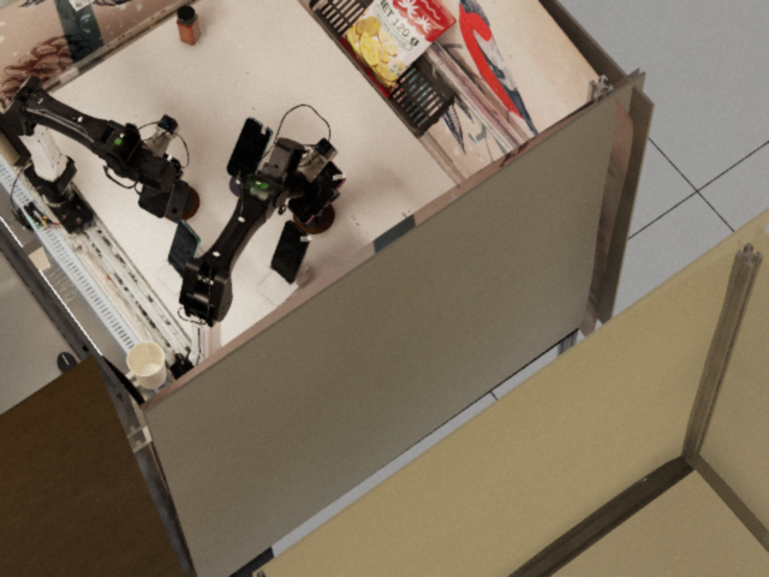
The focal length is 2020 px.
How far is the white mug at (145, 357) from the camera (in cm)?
459.9
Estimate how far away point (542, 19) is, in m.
3.767
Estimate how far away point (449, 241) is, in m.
3.652
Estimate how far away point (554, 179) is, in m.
3.742
